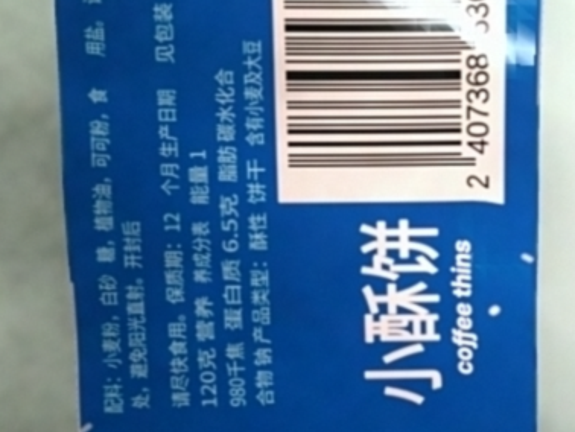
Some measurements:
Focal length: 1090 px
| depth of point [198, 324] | 12.5 centimeters |
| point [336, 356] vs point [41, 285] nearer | point [336, 356] |
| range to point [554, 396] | 18.3 centimeters |
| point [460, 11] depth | 12.0 centimeters |
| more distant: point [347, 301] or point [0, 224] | point [0, 224] |
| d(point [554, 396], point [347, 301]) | 7.2 centimeters |
